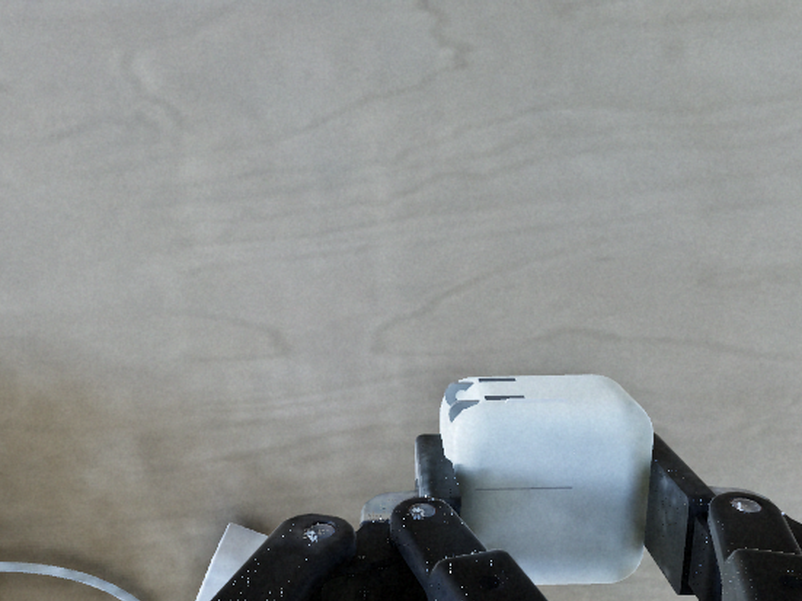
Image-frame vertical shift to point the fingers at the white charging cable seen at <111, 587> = down
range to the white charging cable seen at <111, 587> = 9.0 in
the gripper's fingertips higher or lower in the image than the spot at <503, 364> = lower
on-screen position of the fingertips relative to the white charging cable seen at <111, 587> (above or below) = above
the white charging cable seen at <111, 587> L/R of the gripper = left
